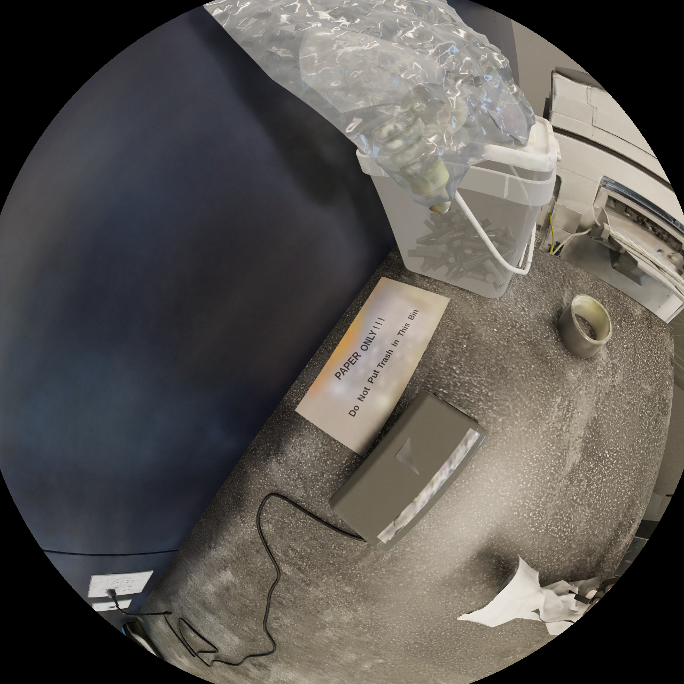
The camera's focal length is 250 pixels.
Query: between the tape roll near x=578, y=344 and the crumpled paper near x=520, y=564 which is further from camera
Result: The tape roll.
Query: What distance separates pixel x=272, y=85 from the camera?
Result: 147 mm.
Query: I'm trying to figure out how much farther back pixel x=266, y=568 is than pixel x=456, y=578. Any idea?
Result: 72 mm.
